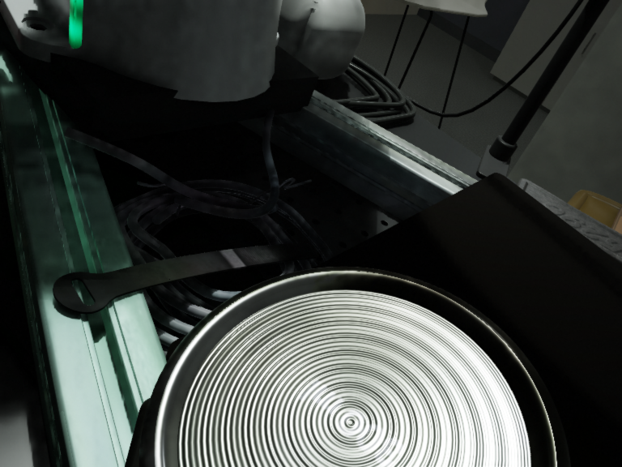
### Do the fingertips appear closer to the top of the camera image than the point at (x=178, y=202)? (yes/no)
No

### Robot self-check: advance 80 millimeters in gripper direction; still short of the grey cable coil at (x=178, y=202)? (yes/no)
Yes

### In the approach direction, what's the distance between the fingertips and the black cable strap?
85 millimeters

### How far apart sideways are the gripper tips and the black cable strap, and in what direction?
Left: 99 millimeters

